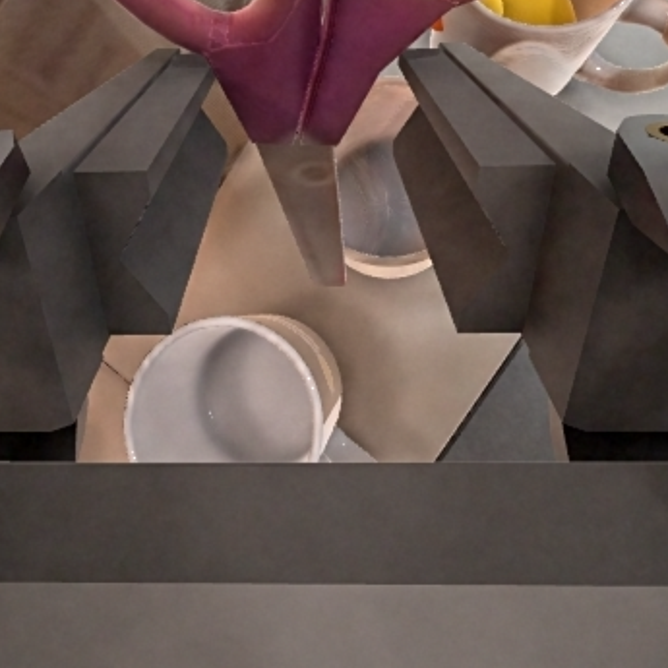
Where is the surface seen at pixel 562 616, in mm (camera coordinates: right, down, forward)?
(7, 9, 23)

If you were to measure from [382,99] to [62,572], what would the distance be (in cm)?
24.9

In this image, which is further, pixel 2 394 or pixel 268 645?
pixel 2 394

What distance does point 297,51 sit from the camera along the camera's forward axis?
8.5 cm

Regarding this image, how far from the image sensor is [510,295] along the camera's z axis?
0.066m

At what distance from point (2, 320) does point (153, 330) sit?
0.064 feet

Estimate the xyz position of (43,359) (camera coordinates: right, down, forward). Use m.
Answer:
(-0.027, 0.001, 0.053)

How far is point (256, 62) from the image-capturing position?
0.087 metres

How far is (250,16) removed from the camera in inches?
3.17

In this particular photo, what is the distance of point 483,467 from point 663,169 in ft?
0.091

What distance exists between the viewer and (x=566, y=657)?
0.022 metres

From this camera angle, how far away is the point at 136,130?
0.205 feet

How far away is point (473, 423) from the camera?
67.3 cm

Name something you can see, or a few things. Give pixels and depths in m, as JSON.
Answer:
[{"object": "purple scissors", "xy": [339, 60], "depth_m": 0.088}]

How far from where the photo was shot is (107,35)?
0.536 feet
